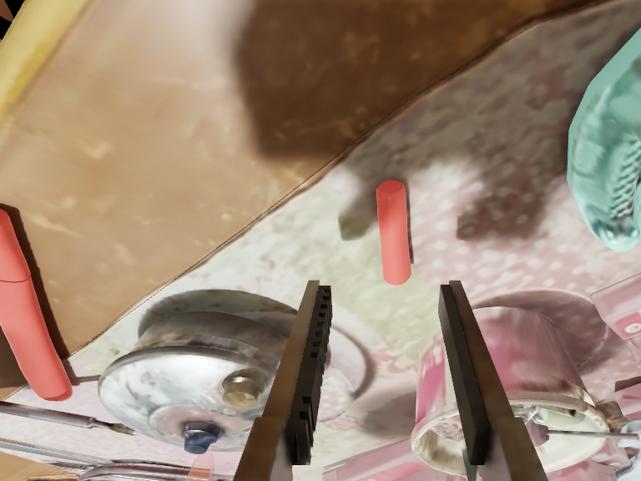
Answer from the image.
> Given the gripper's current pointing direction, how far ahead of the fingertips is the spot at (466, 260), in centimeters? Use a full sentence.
Only counting the approach direction, the spot at (466, 260) is forward of the fingertip plane by 3.2 centimeters.
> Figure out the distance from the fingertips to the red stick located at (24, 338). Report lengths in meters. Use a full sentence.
The red stick located at (24, 338) is located 0.168 meters from the end effector's fingertips.
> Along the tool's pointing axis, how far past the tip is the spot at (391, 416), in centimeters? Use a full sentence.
The approach depth from the fingertips to the spot at (391, 416) is about 6.4 centimeters.
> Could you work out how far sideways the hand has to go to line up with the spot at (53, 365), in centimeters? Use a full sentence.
Seen from the wrist camera, the spot at (53, 365) is offset from the fingertips by 15.9 centimeters left.
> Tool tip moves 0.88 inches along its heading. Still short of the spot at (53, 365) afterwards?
yes
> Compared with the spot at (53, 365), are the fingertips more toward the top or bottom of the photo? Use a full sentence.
The fingertips are nearer the top of the photo than the spot at (53, 365).
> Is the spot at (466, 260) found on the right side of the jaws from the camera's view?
yes
